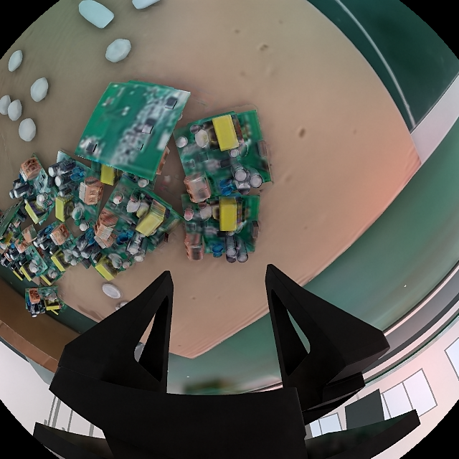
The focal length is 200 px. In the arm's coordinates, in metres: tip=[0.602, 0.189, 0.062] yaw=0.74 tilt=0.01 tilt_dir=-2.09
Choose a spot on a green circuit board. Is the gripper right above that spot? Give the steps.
Green circuit board: at (208, 234)
Where the gripper would land: (217, 247)
Error right in the picture ≈ -0.007 m
Error up in the picture ≈ 0.012 m
Picture right, in the arm's axes = (cos(yaw), sin(yaw)) = (cos(0.74), sin(0.74)) = (0.738, 0.674)
Picture up, in the arm's axes = (-sin(yaw), cos(yaw)) = (-0.674, 0.738)
Move = error right * picture right + error up * picture up = -0.007 * (0.738, 0.674) + 0.012 * (-0.674, 0.738) = (-0.013, 0.004) m
New position = tip + move = (0.602, 0.189) + (-0.013, 0.004) = (0.589, 0.193) m
Distance to move = sqrt((-0.013)^2 + 0.004^2) = 0.014 m
Lined up (within 0.02 m)? 0.014 < 0.02, so yes
